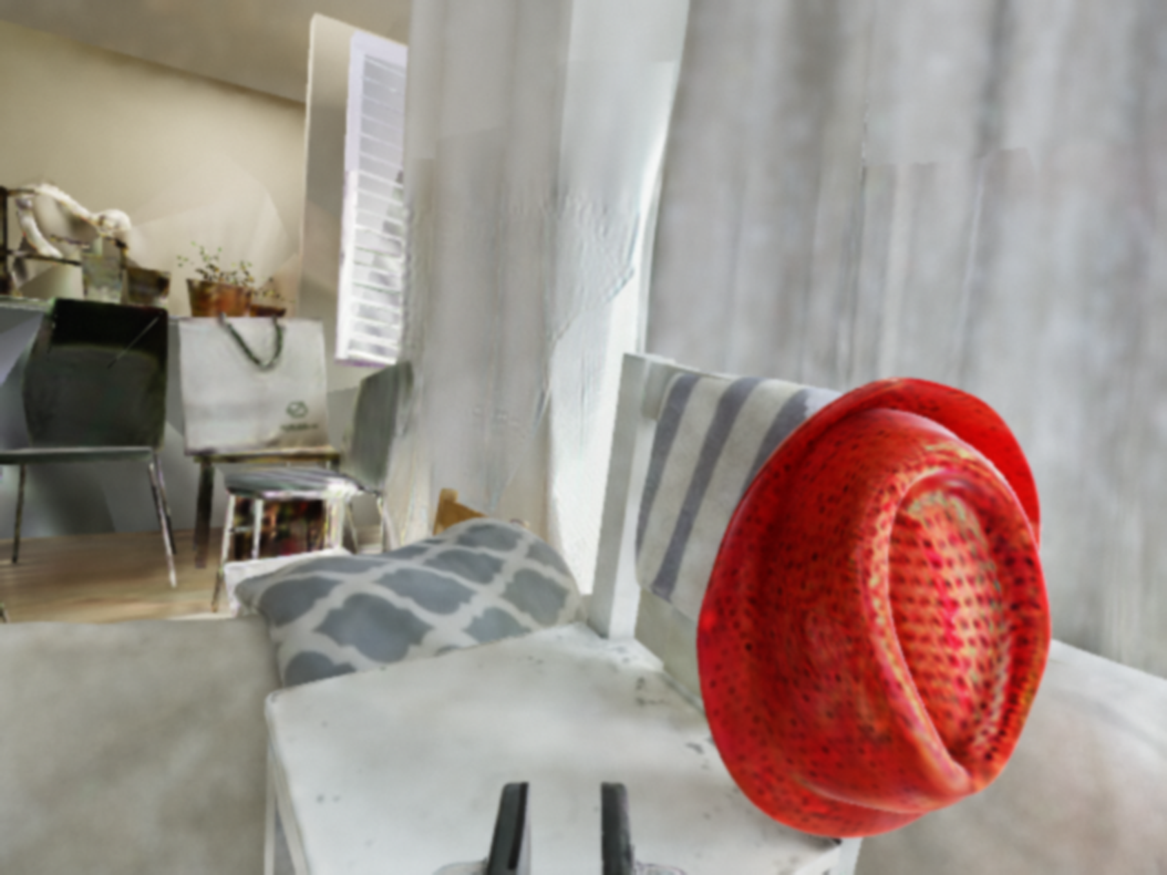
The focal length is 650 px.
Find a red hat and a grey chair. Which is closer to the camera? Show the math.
Red hat: at (921, 602), depth ≈ 29.7 cm
Grey chair: at (334, 493), depth ≈ 196.7 cm
Compare the depths: 29.7 < 196.7
Closer: red hat
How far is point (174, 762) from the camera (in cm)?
55.5
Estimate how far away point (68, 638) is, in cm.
58.1
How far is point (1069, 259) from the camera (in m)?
0.64
